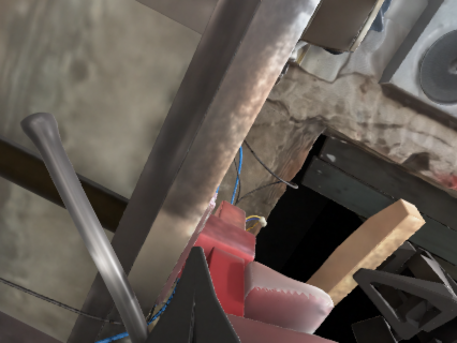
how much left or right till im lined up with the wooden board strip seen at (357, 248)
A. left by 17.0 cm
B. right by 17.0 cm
B
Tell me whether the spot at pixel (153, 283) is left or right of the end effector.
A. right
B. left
B
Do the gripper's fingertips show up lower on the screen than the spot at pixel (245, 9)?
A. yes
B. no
A
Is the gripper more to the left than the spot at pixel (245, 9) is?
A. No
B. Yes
B
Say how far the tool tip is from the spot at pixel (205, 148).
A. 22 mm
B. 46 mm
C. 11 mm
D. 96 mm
D
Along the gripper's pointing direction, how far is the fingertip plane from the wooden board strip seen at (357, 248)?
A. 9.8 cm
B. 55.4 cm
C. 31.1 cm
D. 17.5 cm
A
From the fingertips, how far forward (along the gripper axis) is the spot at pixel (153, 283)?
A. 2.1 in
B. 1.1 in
A
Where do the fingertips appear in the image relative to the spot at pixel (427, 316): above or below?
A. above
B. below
A
